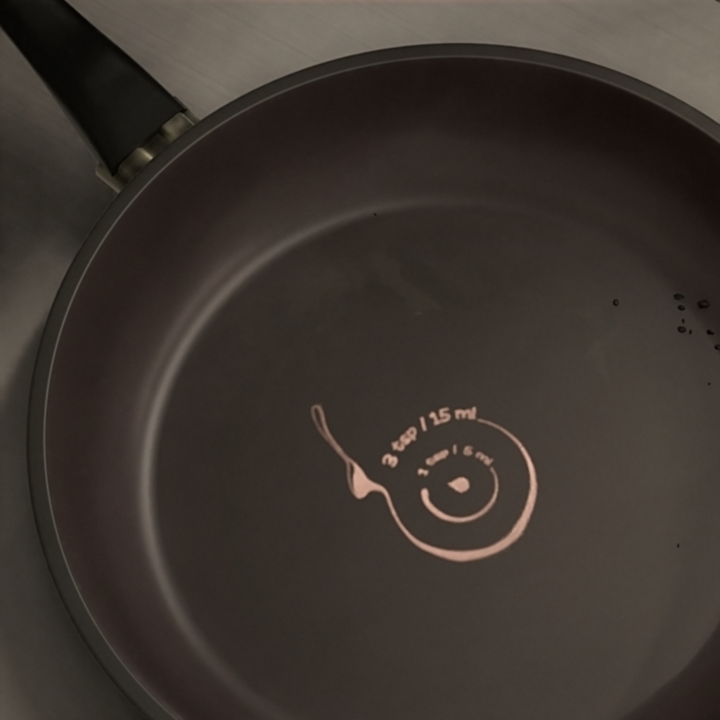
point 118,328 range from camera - 43.7 in.
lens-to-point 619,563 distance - 42.8 in.
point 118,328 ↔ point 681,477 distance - 8.7 in.
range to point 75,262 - 42.7 in.
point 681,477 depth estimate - 43.4 in.
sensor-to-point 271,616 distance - 42.6 in.
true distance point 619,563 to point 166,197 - 8.7 in.
